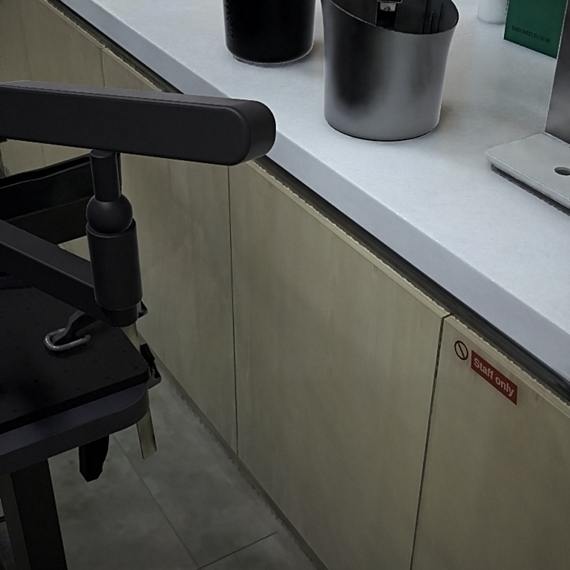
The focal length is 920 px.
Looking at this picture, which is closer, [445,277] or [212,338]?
[445,277]

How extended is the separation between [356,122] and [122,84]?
2.081ft

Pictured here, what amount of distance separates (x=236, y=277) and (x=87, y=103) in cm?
94.0

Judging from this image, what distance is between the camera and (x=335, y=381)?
1.24m

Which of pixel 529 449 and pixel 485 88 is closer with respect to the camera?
pixel 529 449

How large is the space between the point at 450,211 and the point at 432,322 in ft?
0.40

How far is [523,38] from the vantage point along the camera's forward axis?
4.549ft

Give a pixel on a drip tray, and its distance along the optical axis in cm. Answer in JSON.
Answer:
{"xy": [499, 167], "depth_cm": 103.3}

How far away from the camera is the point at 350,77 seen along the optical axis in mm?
1082

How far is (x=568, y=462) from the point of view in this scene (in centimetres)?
87.4

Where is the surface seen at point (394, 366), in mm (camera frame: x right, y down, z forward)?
(130, 97, 1095)

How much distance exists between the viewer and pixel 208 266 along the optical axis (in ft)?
4.95

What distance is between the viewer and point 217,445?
1.89m

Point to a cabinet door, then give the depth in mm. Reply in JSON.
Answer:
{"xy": [320, 402], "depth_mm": 1296}

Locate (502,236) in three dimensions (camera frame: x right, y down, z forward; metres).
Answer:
(0.221, -0.049, 0.937)

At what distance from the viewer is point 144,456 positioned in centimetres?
107.7

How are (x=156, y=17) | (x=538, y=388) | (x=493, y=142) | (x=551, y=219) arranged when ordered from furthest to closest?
1. (x=156, y=17)
2. (x=493, y=142)
3. (x=551, y=219)
4. (x=538, y=388)

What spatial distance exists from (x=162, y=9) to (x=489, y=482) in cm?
95.7

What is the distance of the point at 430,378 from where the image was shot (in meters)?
1.03
